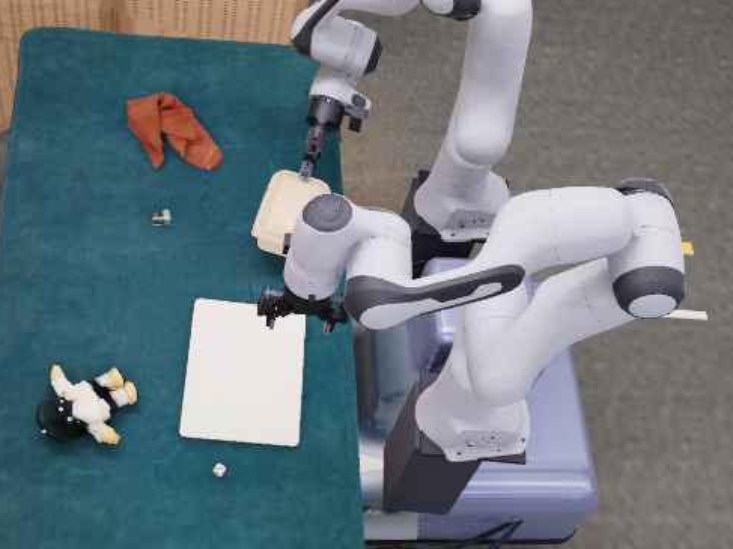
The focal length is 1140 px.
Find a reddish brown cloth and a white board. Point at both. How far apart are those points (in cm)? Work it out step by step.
Reddish brown cloth: at (170, 124), depth: about 243.3 cm
White board: at (225, 369), depth: about 215.5 cm
Gap in the image plane: about 51.8 cm
Depth gap = 243.3 - 215.5 = 27.8 cm
Distance = sqrt(gap in the image plane^2 + depth gap^2) = sqrt(51.8^2 + 27.8^2) = 58.8 cm
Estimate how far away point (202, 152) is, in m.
2.424
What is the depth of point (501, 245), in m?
1.597
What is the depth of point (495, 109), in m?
2.082
